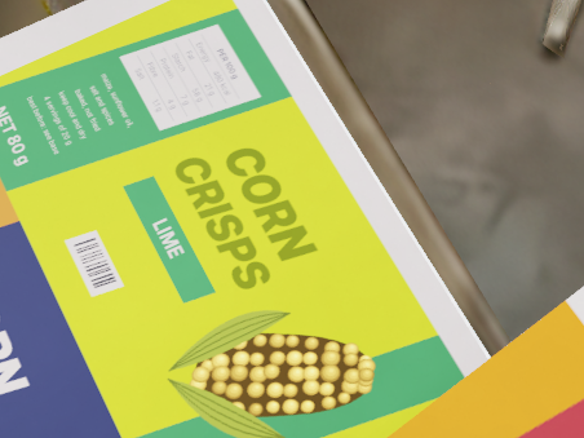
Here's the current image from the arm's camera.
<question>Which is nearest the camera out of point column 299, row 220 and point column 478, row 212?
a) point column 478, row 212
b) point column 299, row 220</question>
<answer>b)</answer>
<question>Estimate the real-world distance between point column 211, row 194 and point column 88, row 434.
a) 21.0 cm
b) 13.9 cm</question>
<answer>b)</answer>
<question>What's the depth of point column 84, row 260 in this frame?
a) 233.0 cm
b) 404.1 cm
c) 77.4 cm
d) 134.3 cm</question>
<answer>c)</answer>
